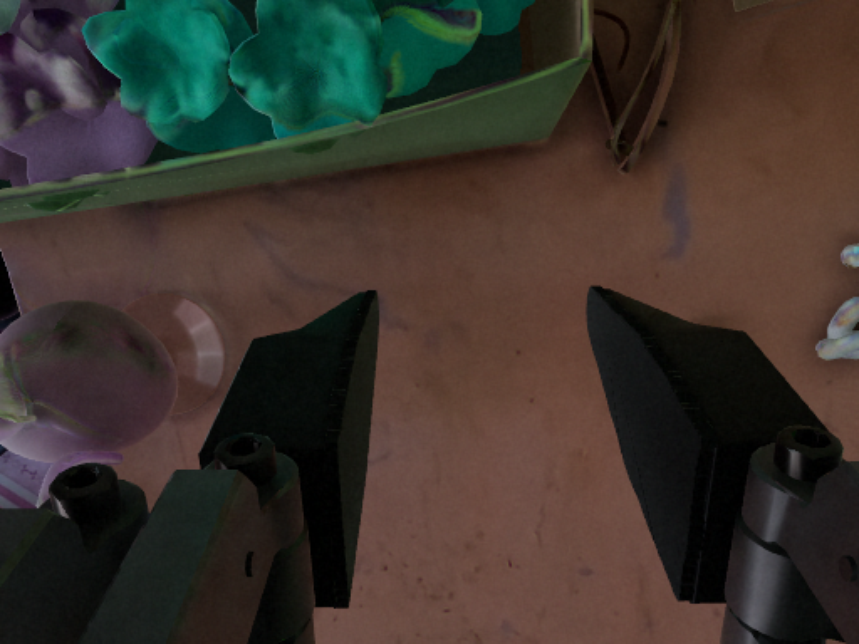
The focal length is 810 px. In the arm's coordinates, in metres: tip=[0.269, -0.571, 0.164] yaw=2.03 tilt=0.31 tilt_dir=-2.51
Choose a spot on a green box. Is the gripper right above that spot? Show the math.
Green box: pixel (524, 108)
Spot straight below the gripper: (482, 263)
Gap right in the image ≈ 0.011 m
Gap up in the image ≈ 0.046 m
Image right, in the arm's axes = (cos(yaw), sin(yaw)) = (cos(2.03), sin(2.03)) = (-0.443, 0.896)
Image up, in the arm's axes = (-sin(yaw), cos(yaw)) = (-0.896, -0.443)
Move = gap right × image right + gap up × image up = 0.011 × (-0.443, 0.896) + 0.046 × (-0.896, -0.443) = (-0.046, -0.011) m
Goal = tip + move = (0.269, -0.571) + (-0.046, -0.011) = (0.223, -0.582) m
Distance to move = √((-0.046)² + (-0.011)²) = 0.047 m
Lined up (within 0.02 m)? 0.047 ≥ 0.02, so no
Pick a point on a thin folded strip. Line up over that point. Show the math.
Thin folded strip: pixel (633, 153)
Spot straight below the gripper: (482, 263)
Gap right in the image ≈ 0.057 m
Gap up in the image ≈ 0.041 m
Image right, in the arm's axes = (cos(yaw), sin(yaw)) = (cos(2.03), sin(2.03)) = (-0.443, 0.896)
Image up, in the arm's axes = (-sin(yaw), cos(yaw)) = (-0.896, -0.443)
Move = gap right × image right + gap up × image up = 0.057 × (-0.443, 0.896) + 0.041 × (-0.896, -0.443) = (-0.062, 0.033) m
Goal = tip + move = (0.269, -0.571) + (-0.062, 0.033) = (0.207, -0.538) m
Distance to move = √((-0.062)² + 0.033²) = 0.070 m
Lined up before the move (within 0.02 m)? 0.070 ≥ 0.02, so no
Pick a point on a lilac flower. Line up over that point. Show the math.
Lilac flower: pixel (34, 74)
Spot straight below the gripper: (482, 263)
Gap right in the image ≈ -0.109 m
Gap up in the image ≈ 0.053 m
Image right, in the arm's axes = (cos(yaw), sin(yaw)) = (cos(2.03), sin(2.03)) = (-0.443, 0.896)
Image up, in the arm's axes = (-sin(yaw), cos(yaw)) = (-0.896, -0.443)
Move = gap right × image right + gap up × image up = -0.109 × (-0.443, 0.896) + 0.053 × (-0.896, -0.443) = (0.001, -0.121) m
Goal = tip + move = (0.269, -0.571) + (0.001, -0.121) = (0.270, -0.692) m
Distance to move = √(0.001² + (-0.121)²) = 0.121 m
Lined up before the move (within 0.02 m)? 0.121 ≥ 0.02, so no
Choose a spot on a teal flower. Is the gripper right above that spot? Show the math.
Teal flower: pixel (165, 93)
Spot straight below the gripper: (482, 263)
Gap right in the image ≈ -0.071 m
Gap up in the image ≈ 0.045 m
Image right, in the arm's axes = (cos(yaw), sin(yaw)) = (cos(2.03), sin(2.03)) = (-0.443, 0.896)
Image up, in the arm's axes = (-sin(yaw), cos(yaw)) = (-0.896, -0.443)
Move = gap right × image right + gap up × image up = -0.071 × (-0.443, 0.896) + 0.045 × (-0.896, -0.443) = (-0.009, -0.084) m
Goal = tip + move = (0.269, -0.571) + (-0.009, -0.084) = (0.260, -0.655) m
Distance to move = √((-0.009)² + (-0.084)²) = 0.084 m
Lined up (within 0.02 m)? 0.084 ≥ 0.02, so no
